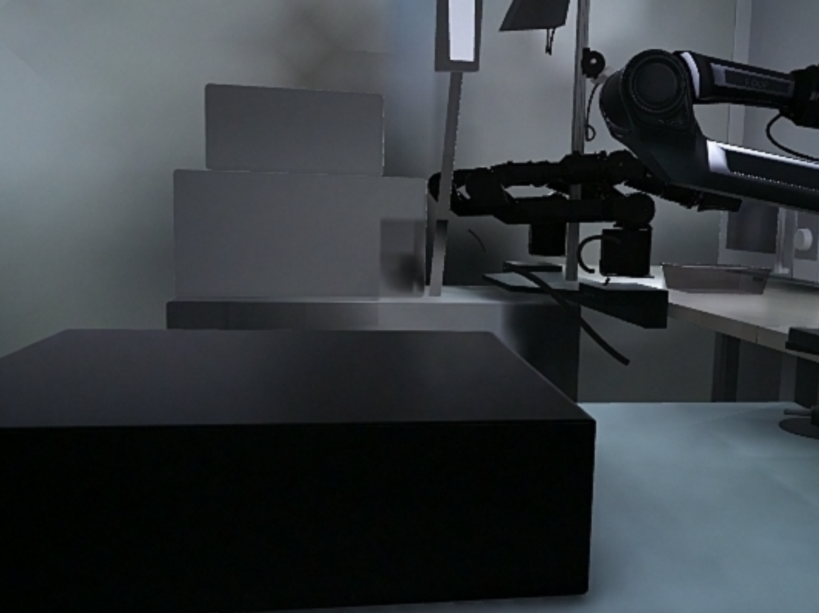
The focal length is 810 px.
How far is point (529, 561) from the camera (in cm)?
30.7
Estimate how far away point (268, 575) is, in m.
0.290
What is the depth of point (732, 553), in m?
0.359
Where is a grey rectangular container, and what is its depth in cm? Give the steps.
Position in the image: (686, 278)
Endpoints: (664, 277), (766, 280)
Size in the image = √((766 - 664)² + (280 - 277)²) = 102 px
True size ≈ 19.9 cm
Distance from the camera = focal length · true size / size in the image = 810 · 19.9 / 102 = 158.0 cm
